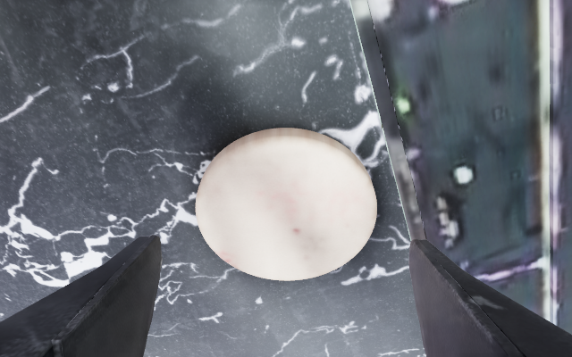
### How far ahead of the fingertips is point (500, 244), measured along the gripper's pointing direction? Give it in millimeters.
Around 72 mm.

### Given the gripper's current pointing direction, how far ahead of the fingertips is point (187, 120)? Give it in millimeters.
Around 45 mm.

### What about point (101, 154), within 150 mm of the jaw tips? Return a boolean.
True

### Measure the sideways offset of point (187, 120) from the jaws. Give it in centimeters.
4.3 cm left.

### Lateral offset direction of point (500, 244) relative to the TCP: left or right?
Right.

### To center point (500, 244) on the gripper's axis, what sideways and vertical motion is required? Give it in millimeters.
121 mm right, 20 mm down.

